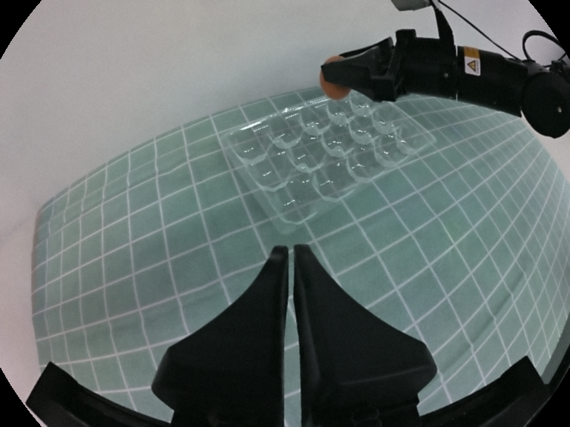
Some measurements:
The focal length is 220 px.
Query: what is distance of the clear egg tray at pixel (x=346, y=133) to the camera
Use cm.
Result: It's 26 cm away.
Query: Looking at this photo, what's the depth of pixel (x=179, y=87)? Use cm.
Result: I'd estimate 25 cm.
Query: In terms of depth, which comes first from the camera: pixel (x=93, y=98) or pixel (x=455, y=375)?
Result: Closer: pixel (x=455, y=375)
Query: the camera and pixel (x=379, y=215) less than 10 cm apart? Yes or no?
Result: No
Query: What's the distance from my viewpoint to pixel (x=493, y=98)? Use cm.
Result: 11 cm or so.
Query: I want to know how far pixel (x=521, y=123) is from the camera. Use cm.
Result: It's 35 cm away.
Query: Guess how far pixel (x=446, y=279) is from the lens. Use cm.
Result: Approximately 18 cm.
